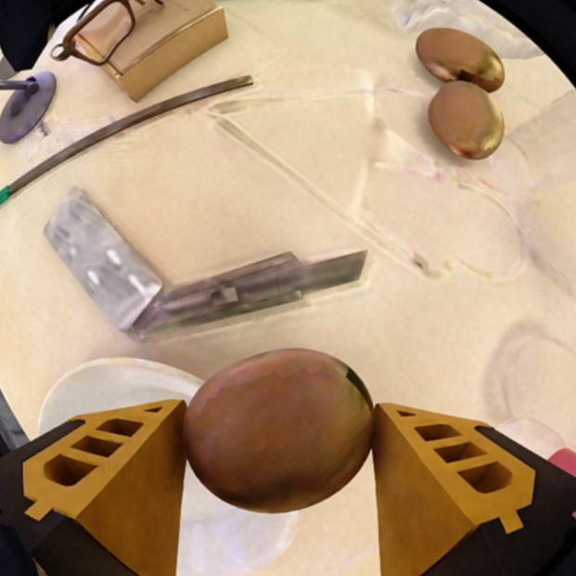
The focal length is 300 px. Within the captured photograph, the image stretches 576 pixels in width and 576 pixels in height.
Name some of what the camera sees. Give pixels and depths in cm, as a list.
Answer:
- dark purple-grey stand (30,95): 16.5 cm
- dark framed glasses (100,21): 11.4 cm
- long thin strip (170,104): 17.8 cm
- brown ovoid (312,441): 6.6 cm
- utility knife (286,273): 18.3 cm

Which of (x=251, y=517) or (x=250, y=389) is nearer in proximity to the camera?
(x=250, y=389)

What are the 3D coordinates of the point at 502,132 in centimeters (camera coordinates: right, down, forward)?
(14.8, -10.8, 15.0)

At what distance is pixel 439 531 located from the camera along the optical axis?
3.6cm

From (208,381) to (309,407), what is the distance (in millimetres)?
31

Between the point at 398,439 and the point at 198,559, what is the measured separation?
0.660 ft

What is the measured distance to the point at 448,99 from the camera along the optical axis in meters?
0.15

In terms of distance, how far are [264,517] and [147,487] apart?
14.8 cm

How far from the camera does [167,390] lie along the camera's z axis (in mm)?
172

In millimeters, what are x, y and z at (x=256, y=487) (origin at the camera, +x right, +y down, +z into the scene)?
(-8, 51, 64)

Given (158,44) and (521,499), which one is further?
(158,44)

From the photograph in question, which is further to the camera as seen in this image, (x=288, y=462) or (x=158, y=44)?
(x=158, y=44)

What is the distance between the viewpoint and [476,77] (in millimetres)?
157

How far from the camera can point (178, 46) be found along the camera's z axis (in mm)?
158

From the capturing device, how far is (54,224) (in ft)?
0.57

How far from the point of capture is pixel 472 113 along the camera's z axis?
0.14 m

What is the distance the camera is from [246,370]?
7.7cm

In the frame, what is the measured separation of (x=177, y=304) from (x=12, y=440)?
450 millimetres
